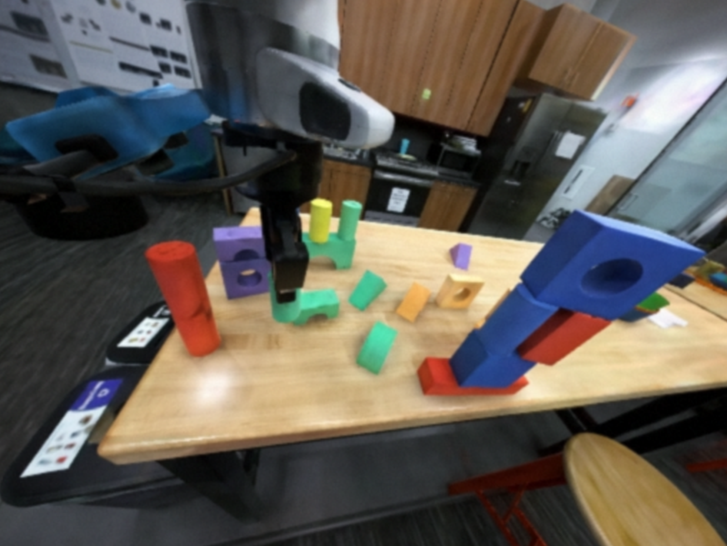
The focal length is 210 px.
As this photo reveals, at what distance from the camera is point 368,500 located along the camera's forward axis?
88.2 centimetres

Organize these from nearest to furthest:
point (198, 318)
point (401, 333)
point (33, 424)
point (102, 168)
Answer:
point (102, 168)
point (198, 318)
point (401, 333)
point (33, 424)

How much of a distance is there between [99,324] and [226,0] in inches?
74.29

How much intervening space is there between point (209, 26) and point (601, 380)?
664 mm

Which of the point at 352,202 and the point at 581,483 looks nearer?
the point at 352,202

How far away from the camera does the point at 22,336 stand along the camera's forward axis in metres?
1.101

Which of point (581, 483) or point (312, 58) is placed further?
point (581, 483)

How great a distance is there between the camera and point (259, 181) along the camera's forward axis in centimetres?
15.7

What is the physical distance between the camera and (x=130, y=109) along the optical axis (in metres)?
0.095

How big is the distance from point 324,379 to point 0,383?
5.626 ft

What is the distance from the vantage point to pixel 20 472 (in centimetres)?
45.2

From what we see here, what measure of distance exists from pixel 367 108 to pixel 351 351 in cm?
30.3

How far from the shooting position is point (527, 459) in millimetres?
1123

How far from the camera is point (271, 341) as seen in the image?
1.045 ft

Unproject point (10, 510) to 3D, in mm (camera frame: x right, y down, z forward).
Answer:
(-1159, 782, 695)

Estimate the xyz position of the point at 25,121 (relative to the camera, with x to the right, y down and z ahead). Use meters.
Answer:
(-0.122, -0.054, 0.077)

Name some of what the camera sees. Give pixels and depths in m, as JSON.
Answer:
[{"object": "orange block", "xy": [467, 283], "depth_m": 0.424}, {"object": "red cylinder block", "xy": [182, 298], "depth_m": 0.222}, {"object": "small purple arch block", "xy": [246, 240], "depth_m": 0.317}, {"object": "long red block", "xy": [441, 383], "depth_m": 0.281}, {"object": "stool", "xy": [610, 469], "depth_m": 0.556}, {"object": "blue block", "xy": [641, 250], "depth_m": 0.159}]

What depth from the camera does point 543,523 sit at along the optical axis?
0.937m
